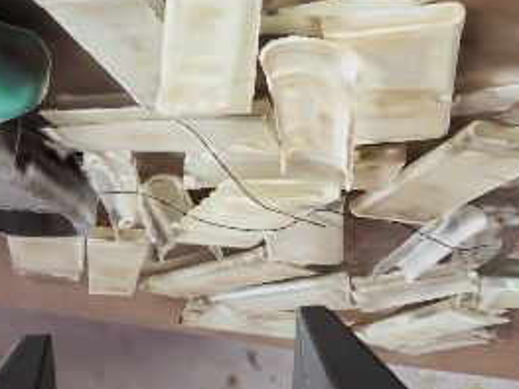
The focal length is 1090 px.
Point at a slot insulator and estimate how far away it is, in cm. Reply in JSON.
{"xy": [223, 2], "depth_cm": 13.4}
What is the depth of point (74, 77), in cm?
17.0
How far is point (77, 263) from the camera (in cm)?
24.1
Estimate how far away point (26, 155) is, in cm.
18.5
